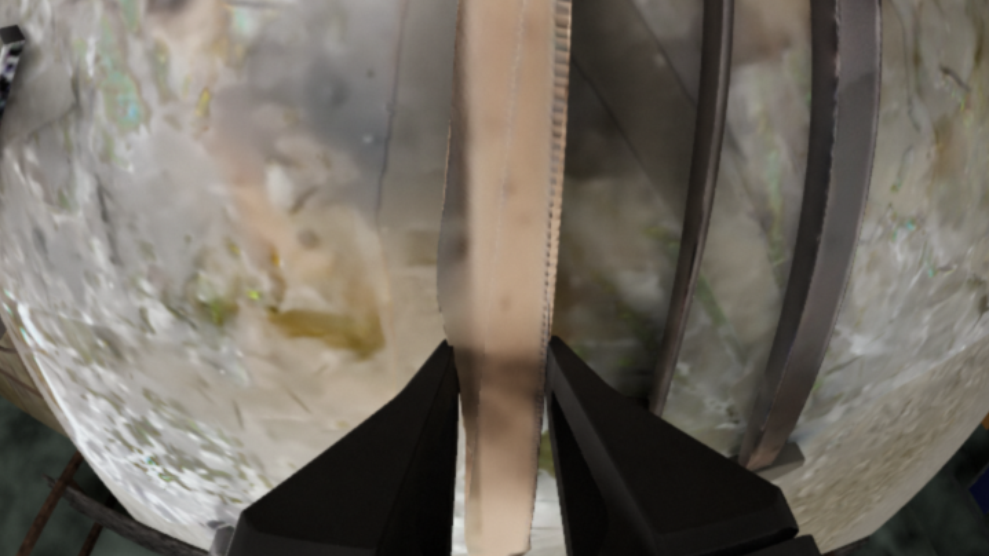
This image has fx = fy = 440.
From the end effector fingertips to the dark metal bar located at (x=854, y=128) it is 15.2 centimeters.
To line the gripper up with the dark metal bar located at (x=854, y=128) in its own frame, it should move 13.5 centimeters to the right and 5.9 centimeters up.
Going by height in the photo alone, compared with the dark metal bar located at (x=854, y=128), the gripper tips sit lower.
